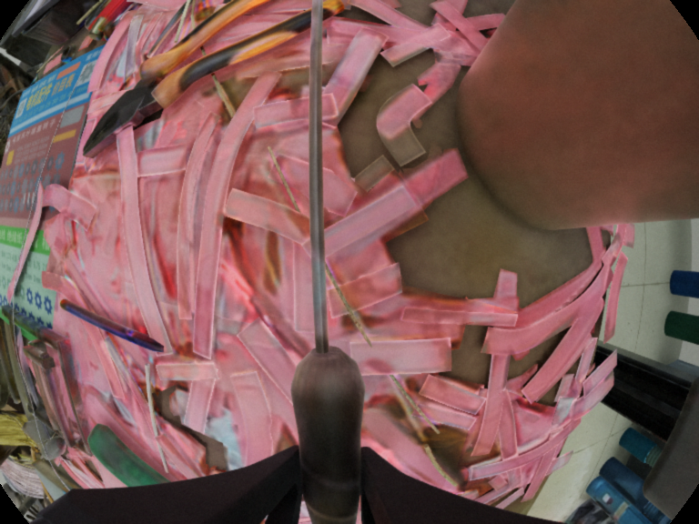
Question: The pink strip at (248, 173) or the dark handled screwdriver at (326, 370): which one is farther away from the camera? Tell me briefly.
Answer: I'd go with the pink strip.

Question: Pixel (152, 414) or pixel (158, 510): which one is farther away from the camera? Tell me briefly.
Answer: I'd go with pixel (152, 414).

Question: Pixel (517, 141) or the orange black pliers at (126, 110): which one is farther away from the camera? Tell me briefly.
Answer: I'd go with the orange black pliers at (126, 110).

